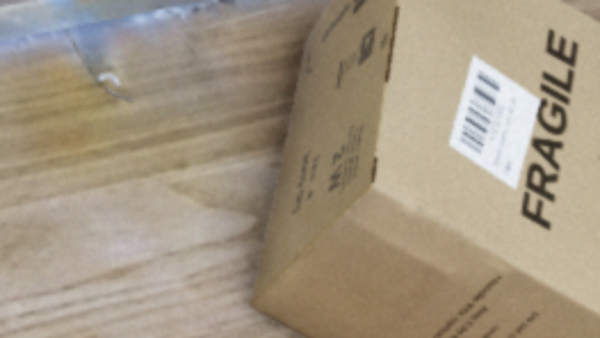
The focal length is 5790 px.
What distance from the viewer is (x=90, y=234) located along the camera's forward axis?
7.094 ft

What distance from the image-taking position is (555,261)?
2.160 metres

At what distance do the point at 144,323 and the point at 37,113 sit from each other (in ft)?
0.313

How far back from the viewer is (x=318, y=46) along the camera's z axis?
2262 mm

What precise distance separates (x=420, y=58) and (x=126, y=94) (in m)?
0.118

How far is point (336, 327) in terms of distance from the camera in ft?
7.162

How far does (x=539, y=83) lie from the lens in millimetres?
2214

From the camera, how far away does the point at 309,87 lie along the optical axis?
88.51 inches

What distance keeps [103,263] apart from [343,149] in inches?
3.93

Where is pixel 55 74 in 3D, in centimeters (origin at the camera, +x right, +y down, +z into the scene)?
(-9.3, -3.6, 220.4)

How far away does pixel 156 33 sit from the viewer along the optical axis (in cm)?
224.9

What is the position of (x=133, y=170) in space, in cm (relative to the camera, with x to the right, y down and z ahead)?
(-6.3, 0.0, 219.6)

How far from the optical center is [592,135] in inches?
87.11
